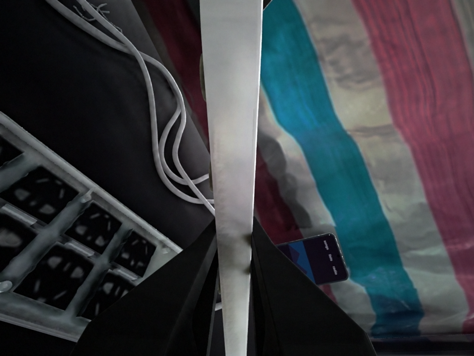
Checking alignment with the white power cable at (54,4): does the arm go left or right?

My answer: left.

How far must the end effector move forward until its tips are level with the white power cable? (Unit: inches)

Looks like 6.1 inches.

